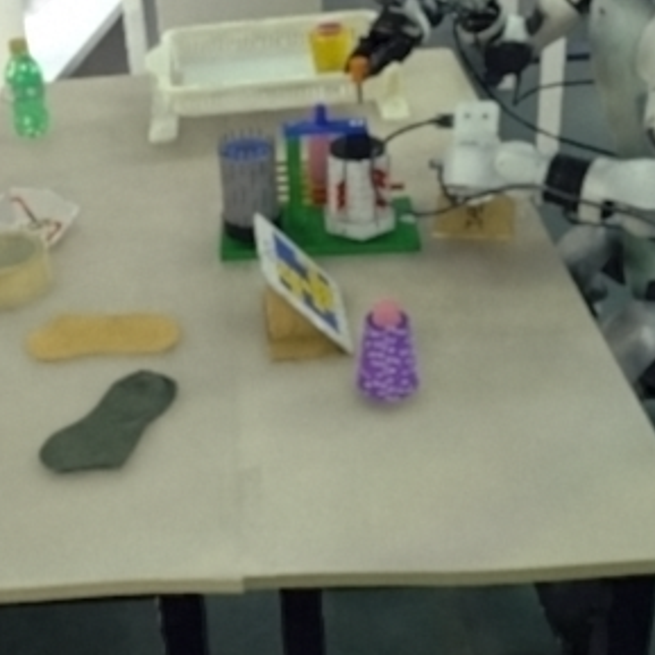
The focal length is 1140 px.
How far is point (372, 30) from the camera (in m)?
1.432
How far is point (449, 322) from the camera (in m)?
1.280
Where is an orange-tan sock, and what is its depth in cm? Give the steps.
Pixel: (89, 341)
Opposite edges: (27, 340), (178, 327)
Span in the image = sqrt((178 - 27)^2 + (340 - 327)^2) = 152 px
Physical span ≈ 17.7 cm
Distance from the camera = focal length * physical span / span in the image = 1140 * 17.7 / 152 = 132.8 cm
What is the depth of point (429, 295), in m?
1.332
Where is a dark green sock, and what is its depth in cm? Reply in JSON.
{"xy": [118, 406], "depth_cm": 119.8}
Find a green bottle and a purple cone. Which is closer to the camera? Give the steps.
Green bottle: at (32, 96), depth ≈ 179.7 cm
Purple cone: at (397, 377), depth ≈ 114.4 cm
Compare the depths: 114.4 < 179.7
Closer: purple cone
